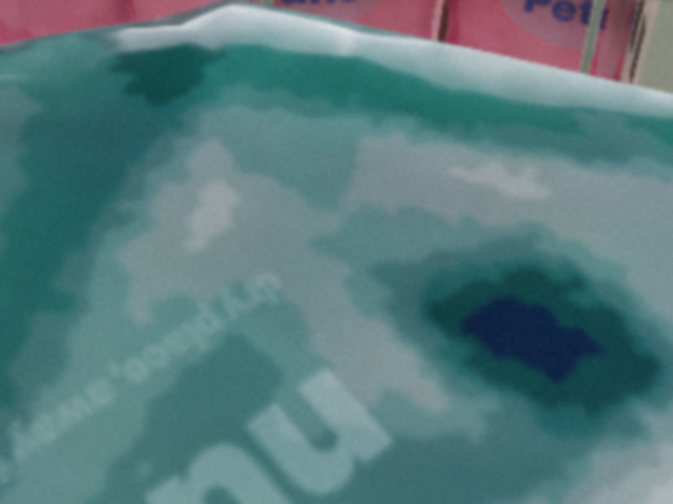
the surface at (531, 164) z distance from camera - 6 inches
estimated depth of the surface at (272, 78) - 7 inches
the surface at (89, 285) distance to camera - 6 inches
